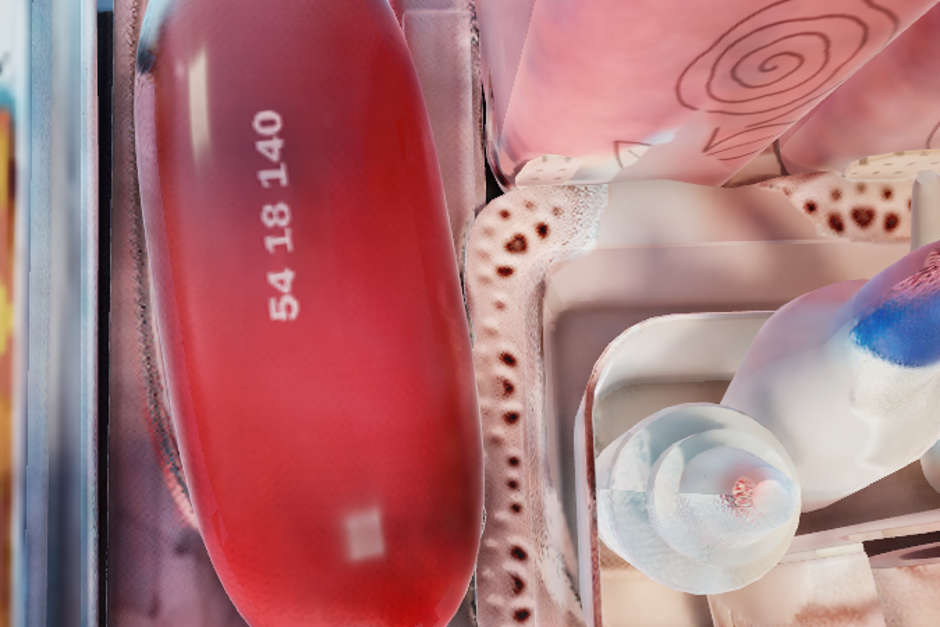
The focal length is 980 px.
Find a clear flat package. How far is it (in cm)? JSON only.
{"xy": [77, 188], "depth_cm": 21.4}
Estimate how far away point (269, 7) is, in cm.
21.4
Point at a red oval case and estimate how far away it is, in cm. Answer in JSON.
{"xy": [334, 155], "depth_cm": 21.0}
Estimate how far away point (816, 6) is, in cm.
16.3
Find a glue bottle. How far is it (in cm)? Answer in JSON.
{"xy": [648, 507], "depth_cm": 17.4}
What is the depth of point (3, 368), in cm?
19.8
